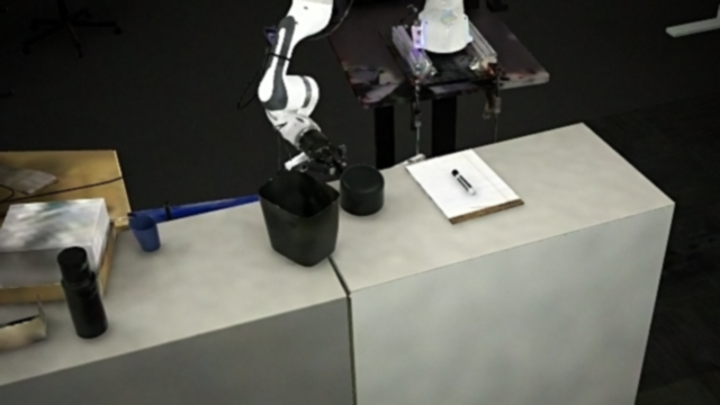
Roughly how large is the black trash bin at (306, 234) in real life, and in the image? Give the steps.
True size: about 25.0 cm
Opposite edges: (292, 170), (316, 264)
Apparent size = sqrt((316 - 292)^2 + (264 - 170)^2) = 97 px
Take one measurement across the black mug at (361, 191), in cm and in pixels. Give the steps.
True size: about 13.8 cm
Opposite edges: (361, 164), (361, 215)
Apparent size = 215 - 164 = 51 px
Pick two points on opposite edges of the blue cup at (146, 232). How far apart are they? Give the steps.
True size: about 10.1 cm
Opposite edges: (138, 215), (155, 250)
Apparent size = sqrt((155 - 138)^2 + (250 - 215)^2) = 39 px
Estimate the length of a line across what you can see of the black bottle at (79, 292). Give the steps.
True size: about 7.4 cm
Opposite edges: (65, 297), (98, 287)
Apparent size = sqrt((98 - 65)^2 + (297 - 287)^2) = 34 px
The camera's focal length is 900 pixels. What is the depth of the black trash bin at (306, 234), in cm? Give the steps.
Depth = focal length * true size / apparent size = 900 * 25.0 / 97 = 232.0 cm
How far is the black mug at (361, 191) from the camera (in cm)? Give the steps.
Depth = focal length * true size / apparent size = 900 * 13.8 / 51 = 243.5 cm
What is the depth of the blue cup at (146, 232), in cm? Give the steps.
Depth = focal length * true size / apparent size = 900 * 10.1 / 39 = 233.1 cm
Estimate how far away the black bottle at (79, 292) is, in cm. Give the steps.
Depth = focal length * true size / apparent size = 900 * 7.4 / 34 = 195.9 cm
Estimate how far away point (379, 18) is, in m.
3.174
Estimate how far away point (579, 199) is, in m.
2.436
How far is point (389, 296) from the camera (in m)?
2.222
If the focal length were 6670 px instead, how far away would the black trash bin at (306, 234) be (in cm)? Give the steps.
Depth = focal length * true size / apparent size = 6670 * 25.0 / 97 = 1719.1 cm
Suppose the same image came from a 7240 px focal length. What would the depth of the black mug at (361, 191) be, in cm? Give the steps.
Depth = focal length * true size / apparent size = 7240 * 13.8 / 51 = 1959.1 cm
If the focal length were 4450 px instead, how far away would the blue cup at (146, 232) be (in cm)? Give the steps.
Depth = focal length * true size / apparent size = 4450 * 10.1 / 39 = 1152.4 cm
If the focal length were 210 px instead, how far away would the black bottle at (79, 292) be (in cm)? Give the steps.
Depth = focal length * true size / apparent size = 210 * 7.4 / 34 = 45.7 cm
